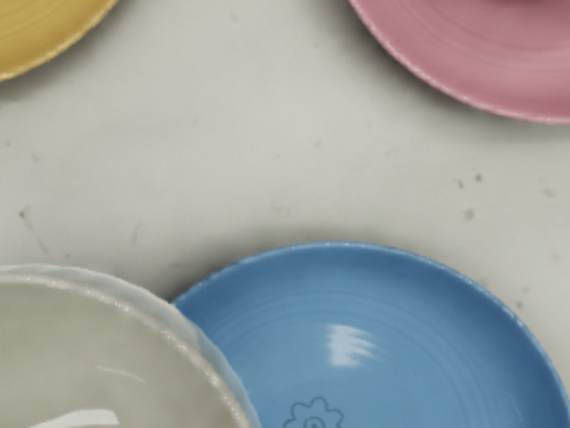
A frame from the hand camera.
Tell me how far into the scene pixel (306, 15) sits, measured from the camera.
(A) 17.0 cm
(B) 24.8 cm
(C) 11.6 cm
B
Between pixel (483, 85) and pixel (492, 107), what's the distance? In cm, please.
2.2 cm
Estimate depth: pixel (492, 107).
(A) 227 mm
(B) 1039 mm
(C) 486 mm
A
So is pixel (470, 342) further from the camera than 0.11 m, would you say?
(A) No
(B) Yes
B
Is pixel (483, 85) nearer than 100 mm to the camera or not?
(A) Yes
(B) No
B
